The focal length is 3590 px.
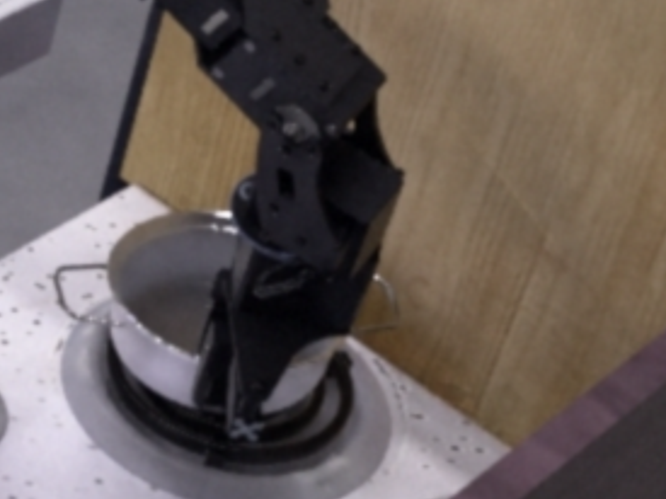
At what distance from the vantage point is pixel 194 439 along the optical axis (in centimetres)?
141.5

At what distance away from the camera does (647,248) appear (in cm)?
139.7

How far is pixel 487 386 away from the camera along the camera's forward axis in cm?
147.6

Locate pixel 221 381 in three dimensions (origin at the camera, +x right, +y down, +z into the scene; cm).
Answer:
(-4.3, 5.1, 137.8)

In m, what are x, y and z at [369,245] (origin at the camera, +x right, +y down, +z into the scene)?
(0.013, -0.001, 1.293)

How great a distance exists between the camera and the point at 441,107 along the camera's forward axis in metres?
1.43

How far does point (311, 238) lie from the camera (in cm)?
127.7

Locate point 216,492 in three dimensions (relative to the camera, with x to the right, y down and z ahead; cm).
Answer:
(-4.6, 9.6, 140.9)

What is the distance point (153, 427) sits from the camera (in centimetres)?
141.9

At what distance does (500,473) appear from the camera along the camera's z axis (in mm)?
901

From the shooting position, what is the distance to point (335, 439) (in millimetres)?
1444

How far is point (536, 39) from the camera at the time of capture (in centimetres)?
139.2
